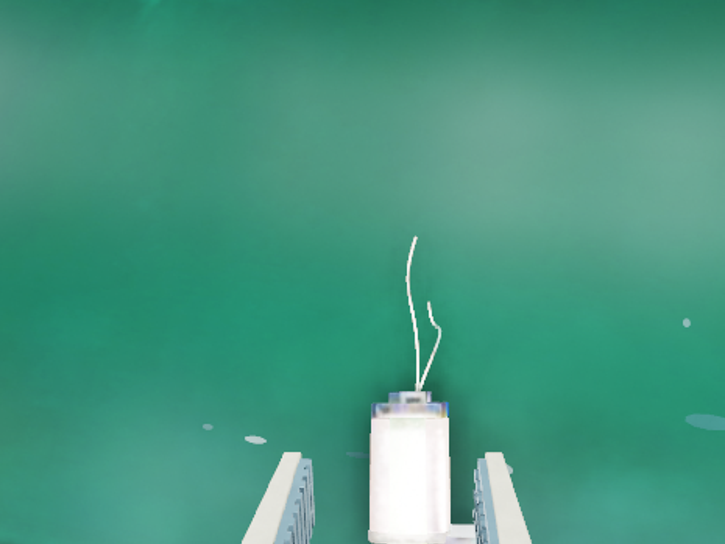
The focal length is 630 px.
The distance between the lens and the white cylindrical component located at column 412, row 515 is 196 millimetres.
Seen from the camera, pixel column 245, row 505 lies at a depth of 226 millimetres.
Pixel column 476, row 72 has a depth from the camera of 239 millimetres.
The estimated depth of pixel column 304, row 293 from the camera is 236 millimetres.
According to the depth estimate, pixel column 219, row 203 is 248 millimetres from the camera.
